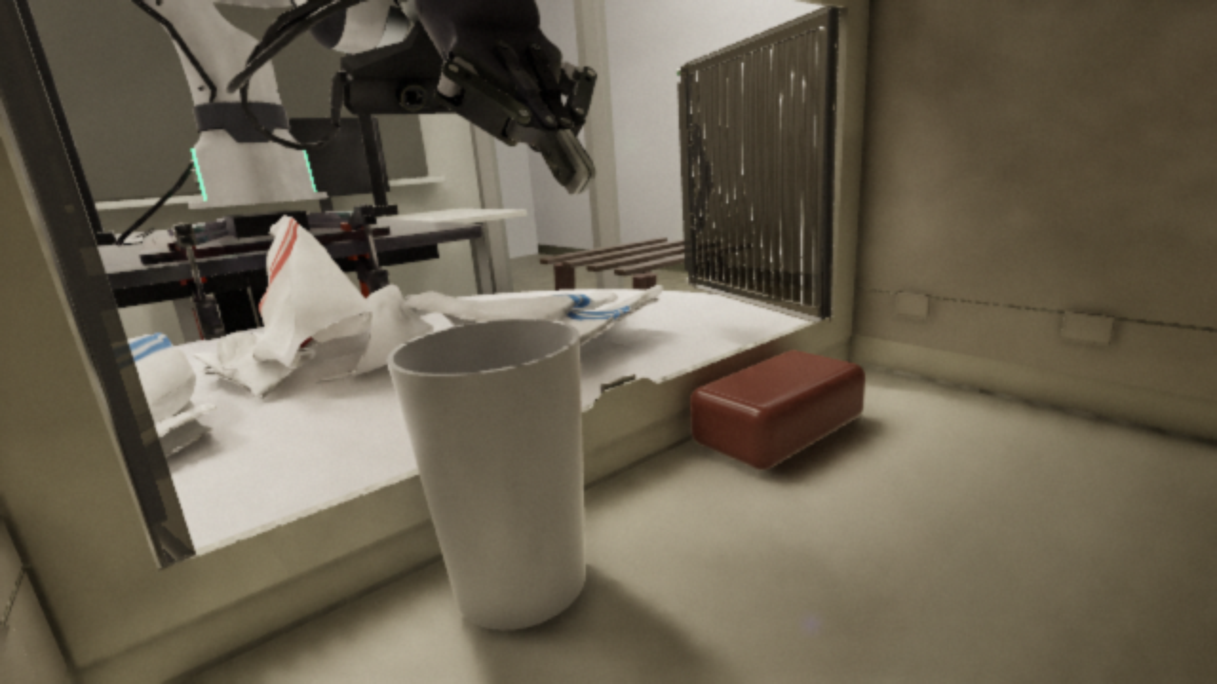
the red rectangular block longest visible dimension: 106mm
width (the cup): 55mm
range the cup near (463, 413) to the red rectangular block near (792, 415): 183mm
the cup max extent: 114mm
